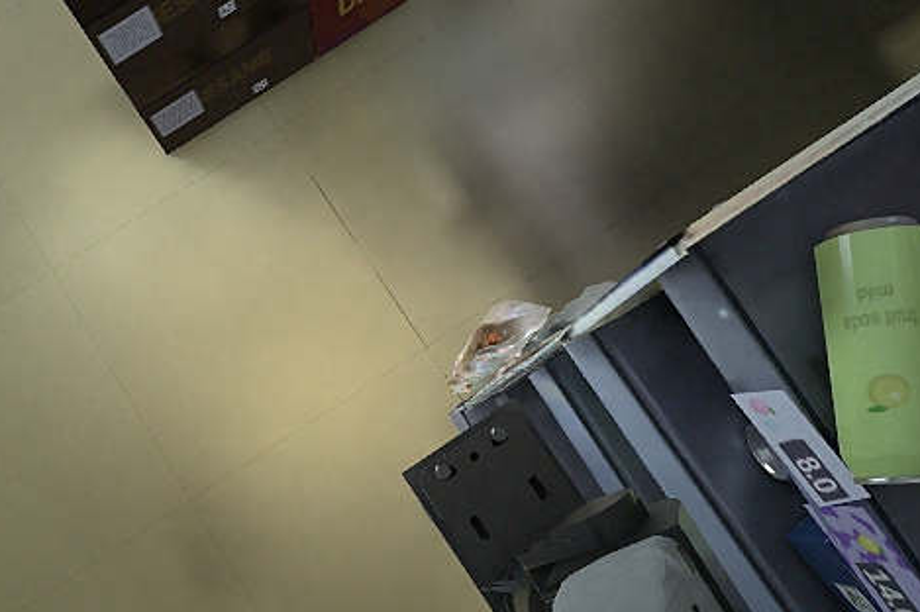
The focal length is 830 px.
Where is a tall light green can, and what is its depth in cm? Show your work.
Pixel: (875, 428)
Endpoints: (868, 219), (907, 484)
Size in pixels = sqrt((907 - 868)^2 + (484 - 219)^2) = 268 px
Actual size: about 14.4 cm
Depth = focal length * actual size / size in pixels = 830 * 14.4 / 268 = 44.6 cm
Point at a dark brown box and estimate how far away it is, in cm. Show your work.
Pixel: (248, 65)
Endpoints: (145, 121), (309, 16)
Size in pixels = sqrt((309 - 145)^2 + (121 - 16)^2) = 195 px
Actual size: about 40.9 cm
Depth = focal length * actual size / size in pixels = 830 * 40.9 / 195 = 174.1 cm
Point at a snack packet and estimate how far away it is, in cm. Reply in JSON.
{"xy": [489, 338], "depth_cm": 94.7}
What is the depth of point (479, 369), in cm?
111.1
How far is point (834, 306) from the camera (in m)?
0.469
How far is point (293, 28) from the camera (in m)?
1.748
